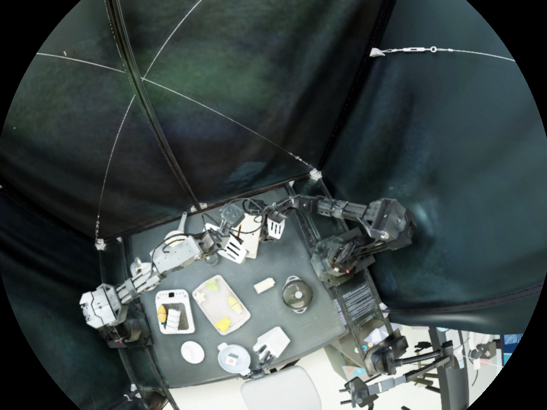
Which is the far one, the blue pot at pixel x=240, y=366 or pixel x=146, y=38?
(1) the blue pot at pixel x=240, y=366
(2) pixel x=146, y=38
1
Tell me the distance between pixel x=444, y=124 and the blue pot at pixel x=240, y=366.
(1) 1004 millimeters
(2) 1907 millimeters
1
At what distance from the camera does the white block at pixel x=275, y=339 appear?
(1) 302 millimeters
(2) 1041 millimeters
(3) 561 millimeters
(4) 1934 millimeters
3
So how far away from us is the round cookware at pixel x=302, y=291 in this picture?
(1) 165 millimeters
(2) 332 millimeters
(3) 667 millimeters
3
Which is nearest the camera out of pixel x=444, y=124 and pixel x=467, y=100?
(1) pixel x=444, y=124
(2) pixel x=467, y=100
2
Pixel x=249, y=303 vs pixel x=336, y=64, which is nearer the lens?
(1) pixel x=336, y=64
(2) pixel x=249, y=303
1
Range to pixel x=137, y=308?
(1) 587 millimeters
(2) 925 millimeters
1
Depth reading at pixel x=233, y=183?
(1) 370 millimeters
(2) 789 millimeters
2
